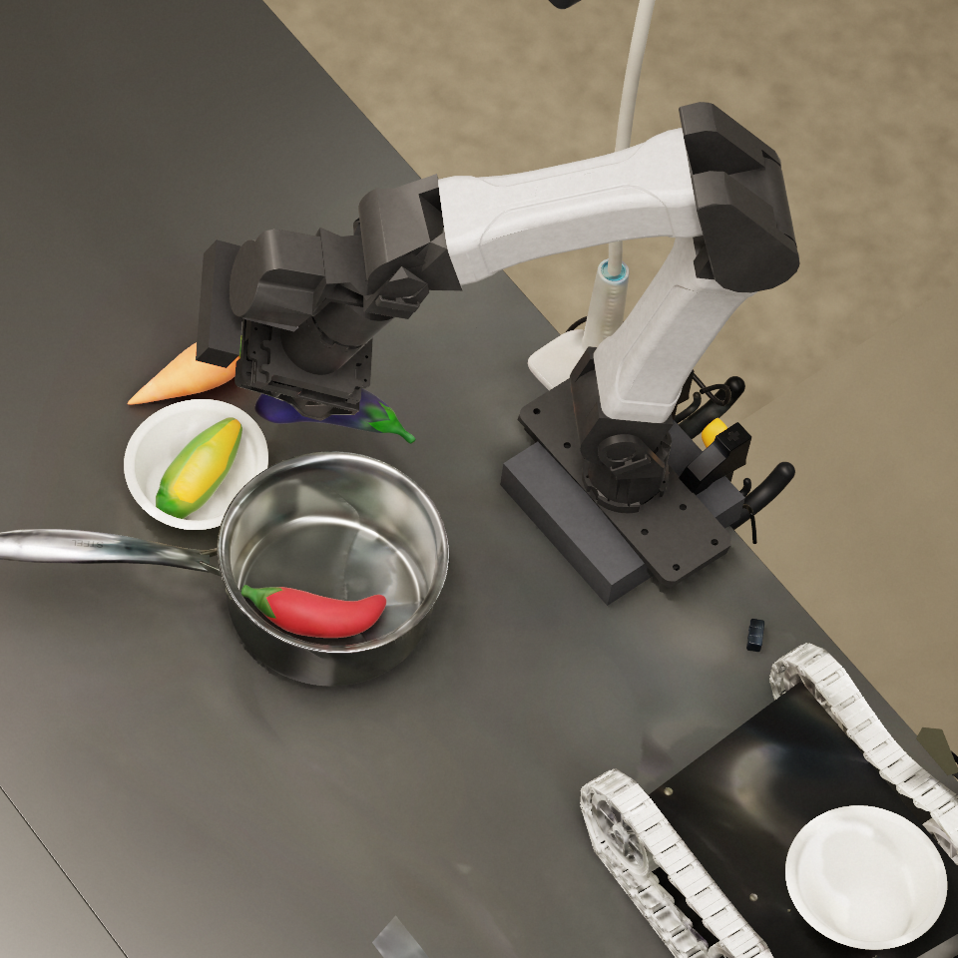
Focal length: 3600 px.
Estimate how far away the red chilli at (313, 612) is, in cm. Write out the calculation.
Physical size ≈ 9.6 cm
Endpoints: (258, 608), (379, 618)
Size in the image = √((379 - 258)² + (618 - 608)²) = 121 px
Distance = focal length × physical size / size in the image = 3600 × 9.6 / 121 = 285.6 cm
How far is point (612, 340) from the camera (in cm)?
276.9
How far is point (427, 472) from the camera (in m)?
2.963
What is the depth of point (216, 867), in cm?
277.1
